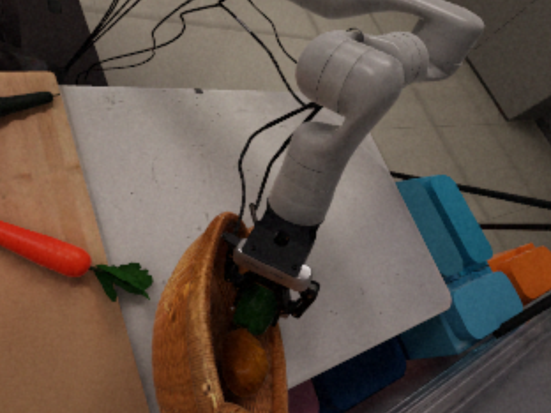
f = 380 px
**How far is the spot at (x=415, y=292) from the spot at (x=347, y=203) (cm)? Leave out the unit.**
23.9

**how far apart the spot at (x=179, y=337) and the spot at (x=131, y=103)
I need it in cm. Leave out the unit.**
50.2

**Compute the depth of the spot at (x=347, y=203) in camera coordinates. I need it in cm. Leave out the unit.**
86.5

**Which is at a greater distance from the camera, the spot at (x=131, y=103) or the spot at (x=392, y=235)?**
spot at (x=392, y=235)

